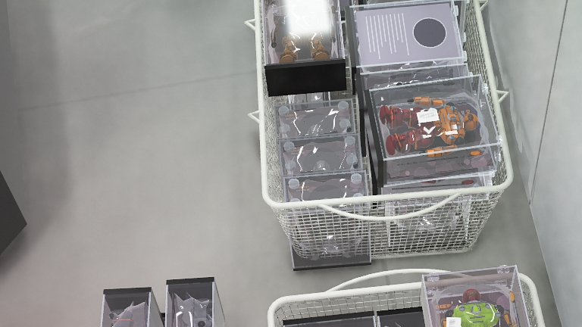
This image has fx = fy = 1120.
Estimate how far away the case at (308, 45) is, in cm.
117.6
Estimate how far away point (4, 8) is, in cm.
139.1
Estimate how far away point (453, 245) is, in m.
1.19
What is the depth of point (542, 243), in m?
1.08
